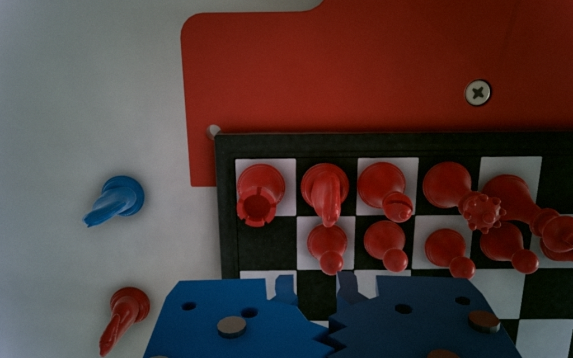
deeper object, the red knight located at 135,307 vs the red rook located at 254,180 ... The red knight.
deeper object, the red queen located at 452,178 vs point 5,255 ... Point 5,255.
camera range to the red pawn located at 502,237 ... 15 cm.
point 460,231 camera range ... 16 cm.
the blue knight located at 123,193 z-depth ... 16 cm.
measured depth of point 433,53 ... 15 cm.
